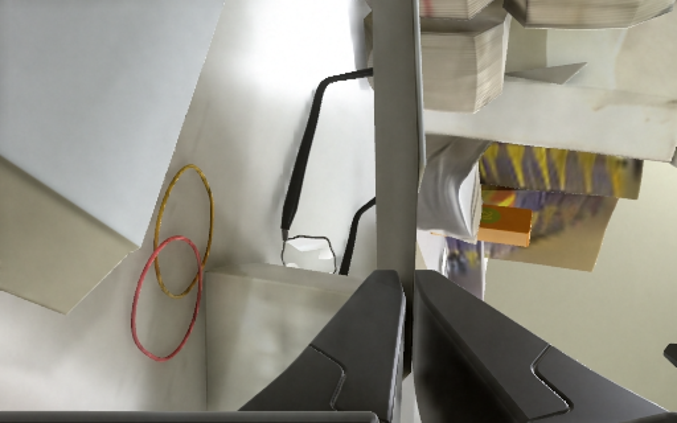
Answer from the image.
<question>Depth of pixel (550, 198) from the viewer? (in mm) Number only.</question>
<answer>967</answer>
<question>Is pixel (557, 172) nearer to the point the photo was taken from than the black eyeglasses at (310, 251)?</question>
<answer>No.</answer>
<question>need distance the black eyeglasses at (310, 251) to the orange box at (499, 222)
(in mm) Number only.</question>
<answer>525</answer>
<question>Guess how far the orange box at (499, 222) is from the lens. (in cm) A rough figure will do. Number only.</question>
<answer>87</answer>
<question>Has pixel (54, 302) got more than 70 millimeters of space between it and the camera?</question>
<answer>Yes.</answer>
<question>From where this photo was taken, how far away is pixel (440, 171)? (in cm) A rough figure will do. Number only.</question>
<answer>69</answer>
